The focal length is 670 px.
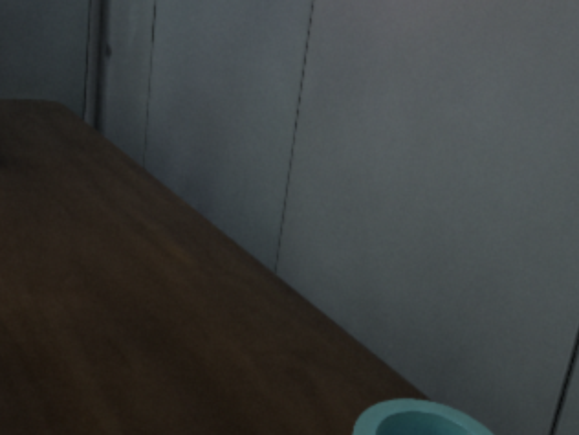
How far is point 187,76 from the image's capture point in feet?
3.066

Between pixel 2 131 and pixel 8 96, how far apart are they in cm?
23.6

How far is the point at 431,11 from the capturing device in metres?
0.533

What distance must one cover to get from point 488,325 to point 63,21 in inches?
36.82

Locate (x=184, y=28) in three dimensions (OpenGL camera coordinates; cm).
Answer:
(-14.6, 26.4, -93.2)

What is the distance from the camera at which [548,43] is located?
0.435m

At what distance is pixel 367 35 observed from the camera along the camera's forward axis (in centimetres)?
61.1

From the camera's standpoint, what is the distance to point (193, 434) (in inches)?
15.17

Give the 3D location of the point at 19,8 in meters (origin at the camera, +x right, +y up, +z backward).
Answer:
(-0.439, 0.342, -1.104)

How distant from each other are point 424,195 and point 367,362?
0.153 metres

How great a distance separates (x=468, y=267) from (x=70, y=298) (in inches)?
11.94

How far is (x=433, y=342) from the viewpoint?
552mm

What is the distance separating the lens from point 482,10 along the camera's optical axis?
484 mm

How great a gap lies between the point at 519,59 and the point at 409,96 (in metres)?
0.121

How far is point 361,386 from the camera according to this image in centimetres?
45.1

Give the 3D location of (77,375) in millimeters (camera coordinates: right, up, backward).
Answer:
(-129, -96, -425)

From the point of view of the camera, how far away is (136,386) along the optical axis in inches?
16.59
